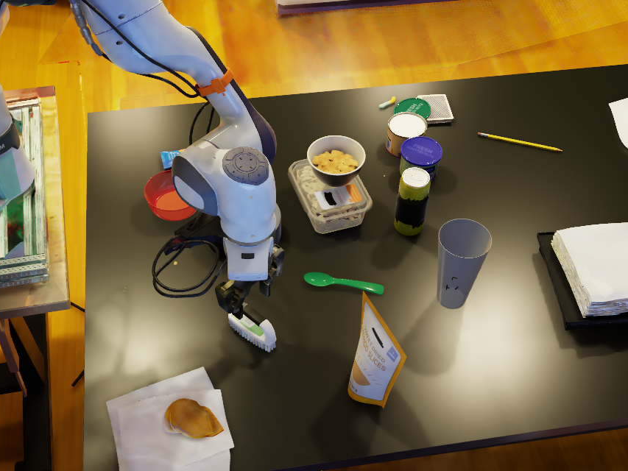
[request] Guess how far the tall cup near (x=454, y=267) is from the lens.
1) 0.91 meters
2) 1.51 meters
[reply] 2
[request] Check whether the distance from the camera to the napkins near (x=149, y=449) is below 3 meters.
1) No
2) Yes
[reply] 2
[request] Estimate how far from the lens the point at (x=461, y=179) is.
1) 3.17 meters
2) 1.86 meters
[reply] 2
